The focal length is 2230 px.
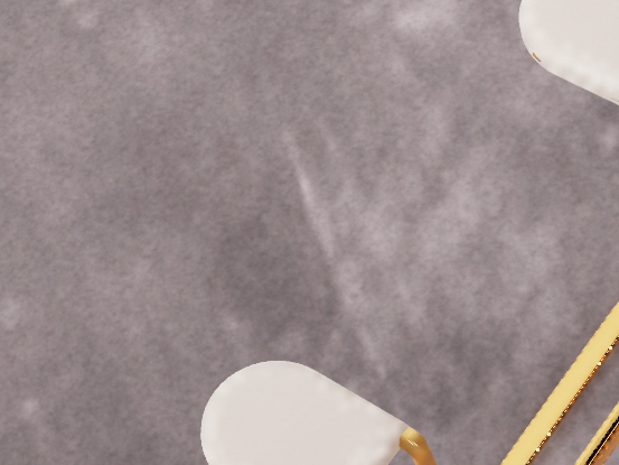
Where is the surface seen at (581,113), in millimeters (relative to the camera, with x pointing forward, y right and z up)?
(505, 61, 27)

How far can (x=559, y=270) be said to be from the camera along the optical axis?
485mm

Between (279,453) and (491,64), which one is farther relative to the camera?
(491,64)

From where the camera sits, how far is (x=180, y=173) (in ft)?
1.70

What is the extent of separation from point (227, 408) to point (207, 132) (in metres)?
0.21

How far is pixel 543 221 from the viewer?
1.615ft

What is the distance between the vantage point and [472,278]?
1.602 feet

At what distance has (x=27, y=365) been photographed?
49.9 centimetres

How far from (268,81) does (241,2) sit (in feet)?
0.08

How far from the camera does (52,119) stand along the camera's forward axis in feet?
1.75

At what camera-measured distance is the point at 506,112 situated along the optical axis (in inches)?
20.03

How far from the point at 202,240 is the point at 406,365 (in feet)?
0.19

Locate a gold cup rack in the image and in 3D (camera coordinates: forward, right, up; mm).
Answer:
(317,447), at (308, 1, -30)

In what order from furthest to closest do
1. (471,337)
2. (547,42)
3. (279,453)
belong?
(471,337) > (547,42) > (279,453)

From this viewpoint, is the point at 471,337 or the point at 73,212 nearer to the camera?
the point at 471,337

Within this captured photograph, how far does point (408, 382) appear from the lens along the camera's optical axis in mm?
478

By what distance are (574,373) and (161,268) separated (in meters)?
0.10

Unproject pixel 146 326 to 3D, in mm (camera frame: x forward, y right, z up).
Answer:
(498, -37, -21)
